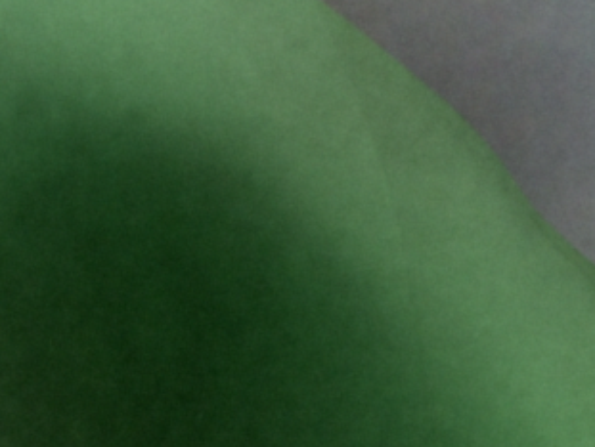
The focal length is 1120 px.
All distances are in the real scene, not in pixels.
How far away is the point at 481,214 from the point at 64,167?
0.109ft

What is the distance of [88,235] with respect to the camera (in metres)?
0.076

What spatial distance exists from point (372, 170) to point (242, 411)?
20mm

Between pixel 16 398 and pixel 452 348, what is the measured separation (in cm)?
3.2

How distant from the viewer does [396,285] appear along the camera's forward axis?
0.270 feet

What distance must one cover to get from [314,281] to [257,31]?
0.019 metres

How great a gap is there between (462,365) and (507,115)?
0.230 ft

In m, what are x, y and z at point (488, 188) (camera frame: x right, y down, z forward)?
(0.015, -0.003, 0.092)

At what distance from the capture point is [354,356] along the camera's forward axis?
81mm

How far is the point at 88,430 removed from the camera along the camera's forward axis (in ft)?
0.262

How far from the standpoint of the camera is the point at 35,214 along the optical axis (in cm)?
7.5

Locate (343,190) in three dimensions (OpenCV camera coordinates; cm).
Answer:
(0.3, -0.2, 8.1)

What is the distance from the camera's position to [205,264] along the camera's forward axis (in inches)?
3.04

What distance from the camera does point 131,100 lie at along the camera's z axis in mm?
76

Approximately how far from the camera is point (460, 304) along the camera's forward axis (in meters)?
0.086

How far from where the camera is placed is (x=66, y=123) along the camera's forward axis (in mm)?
74

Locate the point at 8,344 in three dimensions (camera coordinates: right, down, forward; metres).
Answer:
(-0.020, 0.009, 0.078)
